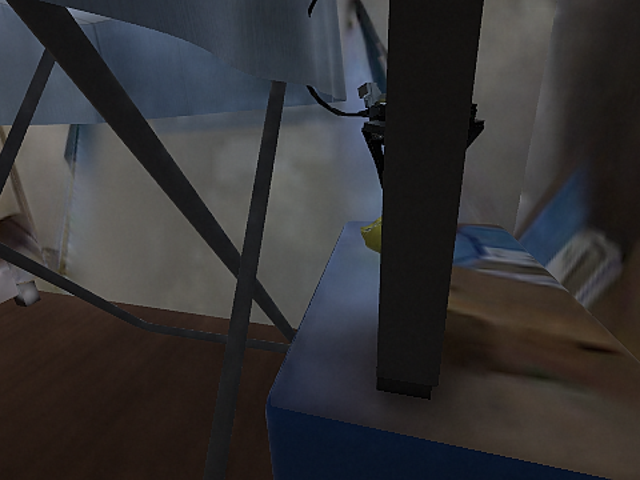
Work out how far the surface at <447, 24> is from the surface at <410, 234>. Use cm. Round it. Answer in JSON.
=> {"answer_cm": 11}
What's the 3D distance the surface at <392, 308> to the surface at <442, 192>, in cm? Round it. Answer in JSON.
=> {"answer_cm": 8}
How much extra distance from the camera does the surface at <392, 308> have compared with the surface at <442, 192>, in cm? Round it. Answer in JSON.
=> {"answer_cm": 3}
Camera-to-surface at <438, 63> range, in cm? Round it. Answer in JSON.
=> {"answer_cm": 17}
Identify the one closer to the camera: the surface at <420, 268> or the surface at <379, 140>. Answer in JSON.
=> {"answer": "surface at <420, 268>"}
